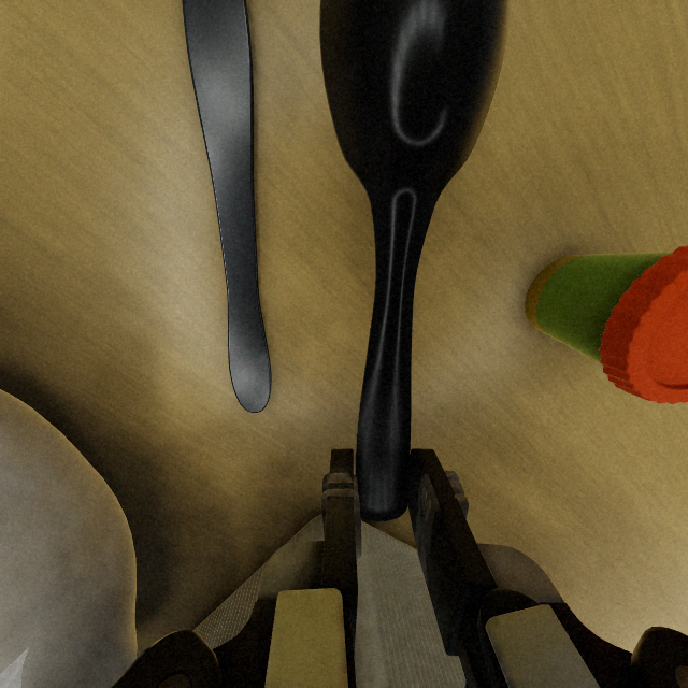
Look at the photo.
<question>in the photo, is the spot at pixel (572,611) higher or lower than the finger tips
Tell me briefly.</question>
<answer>In the photo, the spot at pixel (572,611) appears lower than the finger tips.</answer>
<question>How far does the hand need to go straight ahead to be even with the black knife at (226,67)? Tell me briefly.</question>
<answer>Something like 4.4 centimetres.</answer>
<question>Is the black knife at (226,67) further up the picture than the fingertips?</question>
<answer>Yes.</answer>
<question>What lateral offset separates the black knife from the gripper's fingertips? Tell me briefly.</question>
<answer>5.2 centimetres to the left, roughly.</answer>
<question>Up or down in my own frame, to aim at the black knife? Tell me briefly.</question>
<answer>Up, in its own frame.</answer>
